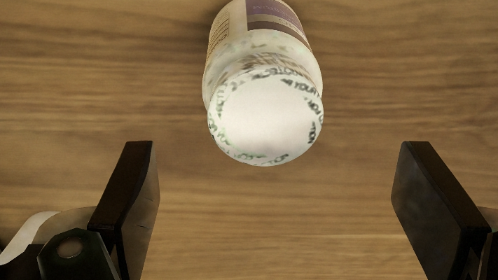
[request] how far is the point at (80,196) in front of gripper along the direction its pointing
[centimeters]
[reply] 10.5 centimeters.
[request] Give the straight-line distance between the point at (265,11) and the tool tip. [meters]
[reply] 0.076 meters.
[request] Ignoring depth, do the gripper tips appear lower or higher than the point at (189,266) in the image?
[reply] Higher.
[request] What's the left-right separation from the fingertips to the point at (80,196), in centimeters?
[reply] 10.7 centimeters left.
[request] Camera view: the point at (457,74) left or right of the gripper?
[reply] Right.
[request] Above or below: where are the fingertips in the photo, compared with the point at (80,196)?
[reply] Above.
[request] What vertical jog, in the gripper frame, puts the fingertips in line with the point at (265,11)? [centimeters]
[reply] 2.3 centimeters up.
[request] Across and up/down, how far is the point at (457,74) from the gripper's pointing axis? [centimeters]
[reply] 10.4 centimeters right, then 1.9 centimeters down.
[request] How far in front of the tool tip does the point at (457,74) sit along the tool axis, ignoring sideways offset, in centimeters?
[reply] 10.6 centimeters.
